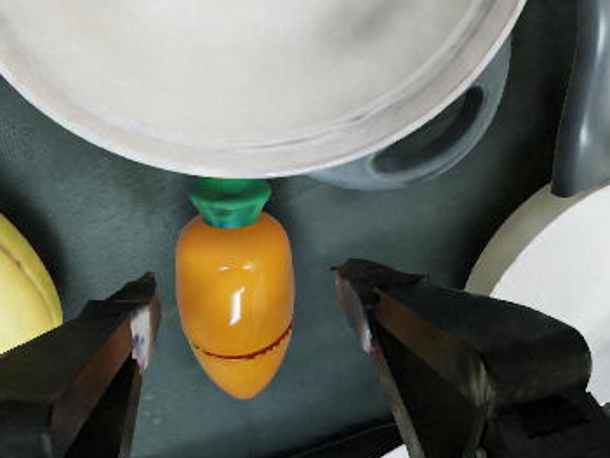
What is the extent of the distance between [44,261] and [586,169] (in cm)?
17.9

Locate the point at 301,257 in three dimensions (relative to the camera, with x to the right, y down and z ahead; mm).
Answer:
(-1, 10, 183)

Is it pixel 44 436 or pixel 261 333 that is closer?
pixel 44 436

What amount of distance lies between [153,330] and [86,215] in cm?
5.0

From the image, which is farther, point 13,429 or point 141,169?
point 141,169

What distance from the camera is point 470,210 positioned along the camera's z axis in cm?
18.5

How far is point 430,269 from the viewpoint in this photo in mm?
195

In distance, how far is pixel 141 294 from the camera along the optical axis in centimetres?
13.3

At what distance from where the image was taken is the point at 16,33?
8.8 centimetres

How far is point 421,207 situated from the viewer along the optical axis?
0.592 feet

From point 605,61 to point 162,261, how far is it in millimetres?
150

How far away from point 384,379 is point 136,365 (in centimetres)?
6.1

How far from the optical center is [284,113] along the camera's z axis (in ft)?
0.391

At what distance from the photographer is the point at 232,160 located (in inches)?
4.13

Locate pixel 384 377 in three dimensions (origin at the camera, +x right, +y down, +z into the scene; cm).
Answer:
(2.0, 3.7, 13.1)

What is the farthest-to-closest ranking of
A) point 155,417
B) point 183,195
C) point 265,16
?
point 155,417 > point 183,195 > point 265,16

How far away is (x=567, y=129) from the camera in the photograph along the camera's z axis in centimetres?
15.1

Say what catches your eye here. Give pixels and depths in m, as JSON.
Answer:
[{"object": "orange carrot", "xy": [242, 288], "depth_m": 0.142}]
